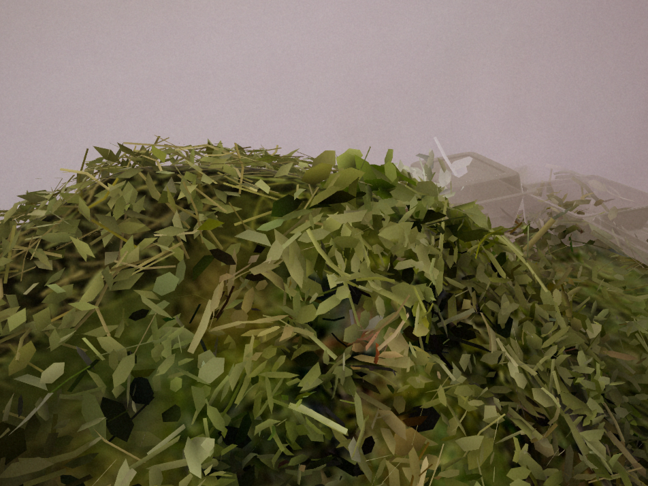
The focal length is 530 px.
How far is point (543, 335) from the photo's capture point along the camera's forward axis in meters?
0.279

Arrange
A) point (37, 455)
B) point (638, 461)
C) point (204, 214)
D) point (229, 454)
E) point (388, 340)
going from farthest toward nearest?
point (638, 461)
point (204, 214)
point (388, 340)
point (229, 454)
point (37, 455)

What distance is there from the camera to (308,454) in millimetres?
223

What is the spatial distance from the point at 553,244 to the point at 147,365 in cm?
46.5

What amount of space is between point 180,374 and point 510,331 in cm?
17.4

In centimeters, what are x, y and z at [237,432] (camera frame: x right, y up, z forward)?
(-3.5, -7.5, 20.9)

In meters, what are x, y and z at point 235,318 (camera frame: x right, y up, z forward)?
(-0.040, -0.034, 0.238)

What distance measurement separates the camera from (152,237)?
27.6cm

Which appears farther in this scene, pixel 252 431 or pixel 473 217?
pixel 473 217

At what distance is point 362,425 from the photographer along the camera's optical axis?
21.5 cm

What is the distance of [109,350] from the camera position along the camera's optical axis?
217mm

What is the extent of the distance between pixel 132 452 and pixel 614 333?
0.377 m

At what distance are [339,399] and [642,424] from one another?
0.232 metres

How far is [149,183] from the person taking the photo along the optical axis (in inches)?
10.89

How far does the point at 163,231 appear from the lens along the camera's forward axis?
26.7cm

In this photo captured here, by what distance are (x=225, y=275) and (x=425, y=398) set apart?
0.352 ft

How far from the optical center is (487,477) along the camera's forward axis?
0.221m

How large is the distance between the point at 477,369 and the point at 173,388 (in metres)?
0.149

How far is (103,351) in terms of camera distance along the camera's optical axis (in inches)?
9.29

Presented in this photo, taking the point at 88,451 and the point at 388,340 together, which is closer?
the point at 88,451

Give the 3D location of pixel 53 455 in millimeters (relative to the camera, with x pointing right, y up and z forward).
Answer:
(-98, -77, 189)

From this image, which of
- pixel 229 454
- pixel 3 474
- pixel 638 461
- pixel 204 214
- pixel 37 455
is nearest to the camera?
pixel 3 474
